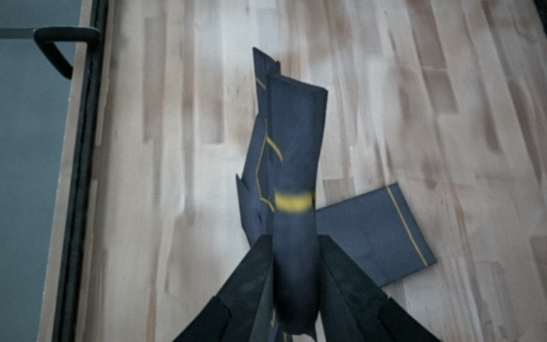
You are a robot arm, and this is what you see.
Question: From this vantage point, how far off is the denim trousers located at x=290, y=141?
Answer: 12.1cm

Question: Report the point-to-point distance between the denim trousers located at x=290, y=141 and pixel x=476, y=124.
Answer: 57.2cm

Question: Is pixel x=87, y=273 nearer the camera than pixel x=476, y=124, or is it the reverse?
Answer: pixel x=87, y=273

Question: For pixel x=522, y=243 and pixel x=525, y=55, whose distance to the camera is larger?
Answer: pixel x=525, y=55

